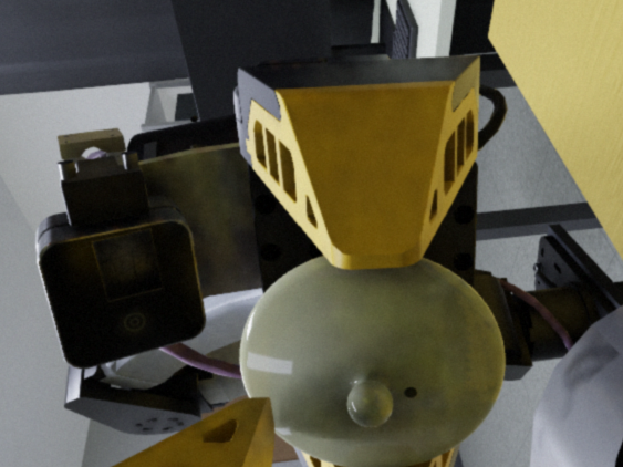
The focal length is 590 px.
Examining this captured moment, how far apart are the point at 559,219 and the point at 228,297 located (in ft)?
5.04

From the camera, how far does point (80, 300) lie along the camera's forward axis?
6.76 inches

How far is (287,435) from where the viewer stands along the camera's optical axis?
124mm

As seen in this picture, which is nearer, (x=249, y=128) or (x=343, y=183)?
(x=343, y=183)

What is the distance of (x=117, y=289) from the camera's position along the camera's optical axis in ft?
0.61

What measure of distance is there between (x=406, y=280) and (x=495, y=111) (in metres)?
0.14

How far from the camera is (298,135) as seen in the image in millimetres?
110

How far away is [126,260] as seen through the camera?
185mm

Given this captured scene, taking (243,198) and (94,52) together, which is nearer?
(243,198)

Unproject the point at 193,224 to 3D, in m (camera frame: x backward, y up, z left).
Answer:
(-0.204, 0.003, 0.039)

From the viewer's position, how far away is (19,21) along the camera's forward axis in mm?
1371

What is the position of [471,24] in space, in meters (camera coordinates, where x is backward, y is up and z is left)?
(-1.621, 0.590, -0.454)

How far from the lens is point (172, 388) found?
0.46 metres

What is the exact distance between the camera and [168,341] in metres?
0.19

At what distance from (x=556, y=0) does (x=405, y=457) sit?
0.51 metres

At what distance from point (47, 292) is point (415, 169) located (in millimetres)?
114
